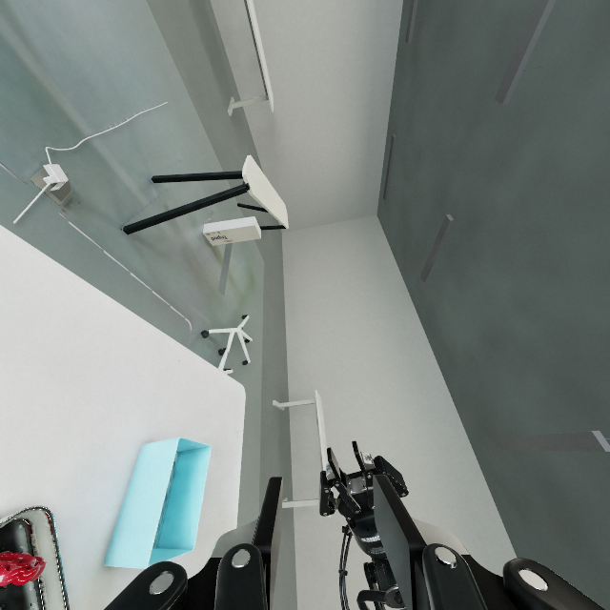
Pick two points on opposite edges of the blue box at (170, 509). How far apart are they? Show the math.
True size ~ 12.6 cm
Opposite edges: (125, 494), (199, 519)
Size in pixels = sqrt((199 - 125)**2 + (519 - 494)**2) = 78 px
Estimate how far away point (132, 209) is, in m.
1.40
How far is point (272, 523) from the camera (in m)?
0.08
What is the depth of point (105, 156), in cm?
126.2
